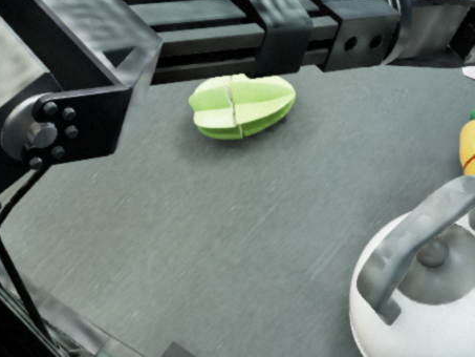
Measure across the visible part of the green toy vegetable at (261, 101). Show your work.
Physical size ≈ 4.6 cm
Opposite edges: (235, 106), (295, 95)
Size in the image = √((295 − 235)² + (106 − 95)²) = 61 px
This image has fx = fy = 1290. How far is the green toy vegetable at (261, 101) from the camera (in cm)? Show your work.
Depth = focal length × physical size / size in the image = 1290 × 4.6 / 61 = 97.3 cm
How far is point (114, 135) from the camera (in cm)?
44.3
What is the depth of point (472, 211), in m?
0.784
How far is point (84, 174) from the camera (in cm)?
98.9
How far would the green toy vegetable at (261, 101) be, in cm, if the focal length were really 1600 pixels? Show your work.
Depth = focal length × physical size / size in the image = 1600 × 4.6 / 61 = 120.7 cm
